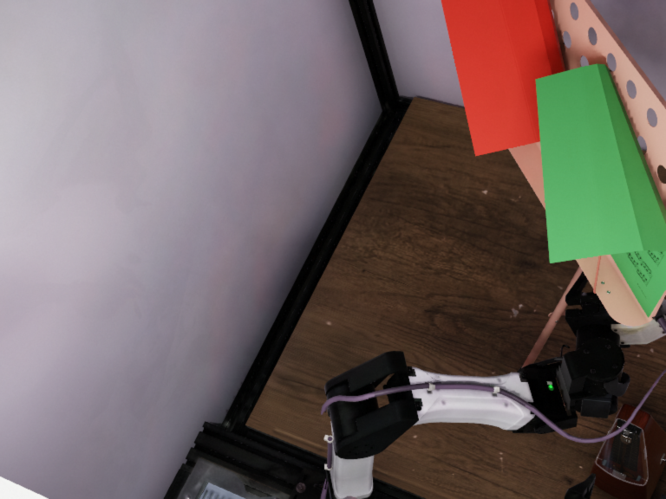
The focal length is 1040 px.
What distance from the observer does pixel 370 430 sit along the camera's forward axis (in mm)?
1232

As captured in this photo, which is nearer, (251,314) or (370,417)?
(370,417)

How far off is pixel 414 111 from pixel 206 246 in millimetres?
578

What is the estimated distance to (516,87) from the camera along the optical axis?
1.202 m

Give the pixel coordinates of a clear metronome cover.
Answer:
(617, 450)

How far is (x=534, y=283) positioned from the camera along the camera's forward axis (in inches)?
69.01

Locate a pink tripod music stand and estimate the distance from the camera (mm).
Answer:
(656, 144), 1083 mm

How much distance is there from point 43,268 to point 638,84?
0.727 meters

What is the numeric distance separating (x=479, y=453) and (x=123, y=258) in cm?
63.7

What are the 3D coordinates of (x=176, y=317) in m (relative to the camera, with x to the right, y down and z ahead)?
(-0.239, 0.104, 1.589)

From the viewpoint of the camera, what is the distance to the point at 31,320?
1.283 m

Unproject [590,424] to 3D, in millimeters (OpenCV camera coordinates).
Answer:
(399, 271, 1613)

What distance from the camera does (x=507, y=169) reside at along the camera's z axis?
6.159 feet

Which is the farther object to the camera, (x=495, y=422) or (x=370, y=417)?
(x=495, y=422)

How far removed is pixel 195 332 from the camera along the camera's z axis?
1.654 m

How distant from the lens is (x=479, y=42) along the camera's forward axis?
47.18 inches

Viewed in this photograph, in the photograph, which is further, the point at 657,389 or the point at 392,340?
the point at 392,340

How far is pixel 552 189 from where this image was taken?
3.704 feet

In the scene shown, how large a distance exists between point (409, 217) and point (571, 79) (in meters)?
0.759
